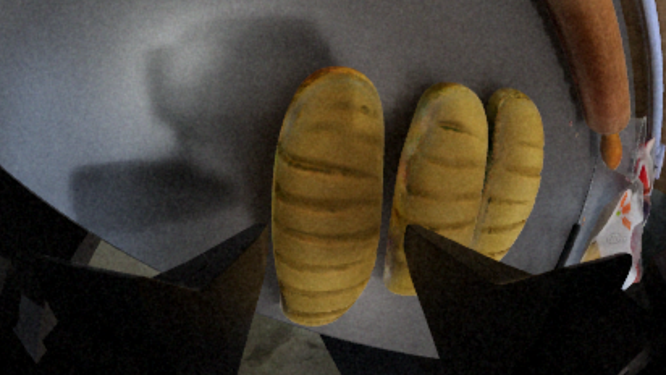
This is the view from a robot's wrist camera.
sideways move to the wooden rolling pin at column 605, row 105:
257 millimetres to the right
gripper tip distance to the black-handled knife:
403 millimetres
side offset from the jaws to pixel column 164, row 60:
67 millimetres to the left
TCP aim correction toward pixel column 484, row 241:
100 millimetres to the right and 35 millimetres down
